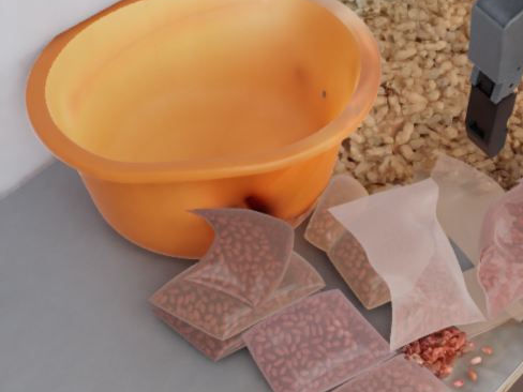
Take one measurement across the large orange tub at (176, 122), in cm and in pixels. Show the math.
Real size ~ 45.5 cm
Edges: (60, 159), (380, 56)
Apparent size = sqrt((380 - 60)**2 + (159 - 56)**2) = 336 px
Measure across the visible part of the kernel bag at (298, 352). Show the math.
Real size ~ 15.1 cm
Edges: (262, 372), (365, 318)
Apparent size = sqrt((365 - 262)**2 + (372 - 318)**2) = 116 px
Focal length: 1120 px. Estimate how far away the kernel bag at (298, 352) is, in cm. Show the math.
Depth = focal length * real size / apparent size = 1120 * 15.1 / 116 = 145.8 cm
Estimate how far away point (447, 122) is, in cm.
168.0
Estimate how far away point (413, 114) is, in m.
1.710
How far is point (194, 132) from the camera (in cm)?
177.1
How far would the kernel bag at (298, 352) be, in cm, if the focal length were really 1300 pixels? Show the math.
Depth = focal length * real size / apparent size = 1300 * 15.1 / 116 = 169.2 cm
